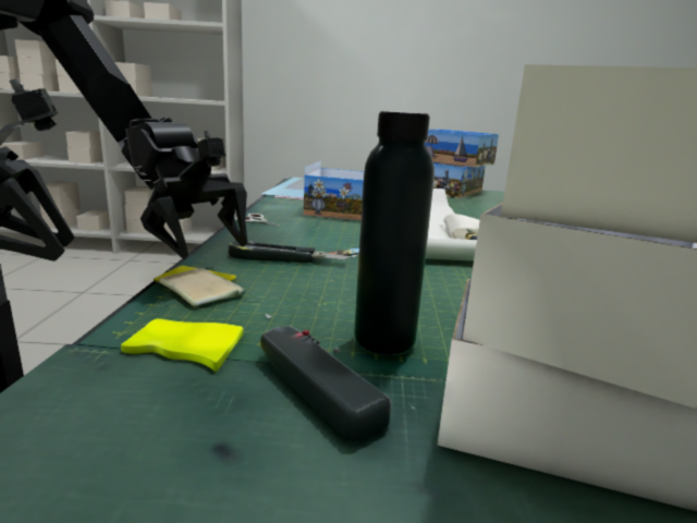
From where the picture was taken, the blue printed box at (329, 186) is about one hundred seven centimetres away.
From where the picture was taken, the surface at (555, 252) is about thirty centimetres away.
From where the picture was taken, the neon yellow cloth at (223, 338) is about fifty centimetres away.
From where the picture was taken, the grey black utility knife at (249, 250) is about seventy-seven centimetres away.
